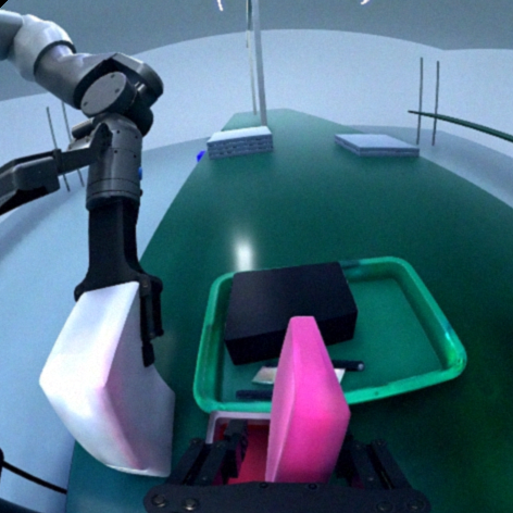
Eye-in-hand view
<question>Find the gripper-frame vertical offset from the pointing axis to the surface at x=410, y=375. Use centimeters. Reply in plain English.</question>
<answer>The gripper's vertical error to the surface at x=410, y=375, expressed in its own frame, is 2.3 cm down.</answer>
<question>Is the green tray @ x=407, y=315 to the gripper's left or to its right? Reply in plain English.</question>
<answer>To grasp the green tray @ x=407, y=315, the jaws have to slide right.</answer>
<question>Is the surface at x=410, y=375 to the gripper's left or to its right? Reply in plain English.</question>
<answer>To grasp the surface at x=410, y=375, the jaws have to slide right.</answer>
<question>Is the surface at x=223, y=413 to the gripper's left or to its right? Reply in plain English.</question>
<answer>To grasp the surface at x=223, y=413, the jaws have to slide left.</answer>
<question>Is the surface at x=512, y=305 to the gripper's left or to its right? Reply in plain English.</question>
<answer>To grasp the surface at x=512, y=305, the jaws have to slide right.</answer>
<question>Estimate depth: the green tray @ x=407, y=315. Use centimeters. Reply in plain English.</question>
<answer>Looking through the camera, the green tray @ x=407, y=315 is about 31.2 cm away.</answer>
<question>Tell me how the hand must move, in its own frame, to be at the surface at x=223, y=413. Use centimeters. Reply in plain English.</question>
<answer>Measured from the fingertips in the end effector's frame, the surface at x=223, y=413 lies 5.3 cm left, 2.7 cm down and 6.3 cm forward.</answer>
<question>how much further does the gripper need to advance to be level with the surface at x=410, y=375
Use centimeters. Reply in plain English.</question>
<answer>Projected onto the approach axis, the distance from the fingertips to the surface at x=410, y=375 comes to 12.3 cm.</answer>
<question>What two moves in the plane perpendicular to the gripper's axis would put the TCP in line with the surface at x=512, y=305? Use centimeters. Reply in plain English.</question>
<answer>Aligning the claw with the surface at x=512, y=305 in the gripper frame takes 33.7 cm right and 3.2 cm up.</answer>
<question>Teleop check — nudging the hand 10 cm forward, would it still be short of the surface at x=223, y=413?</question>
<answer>no</answer>
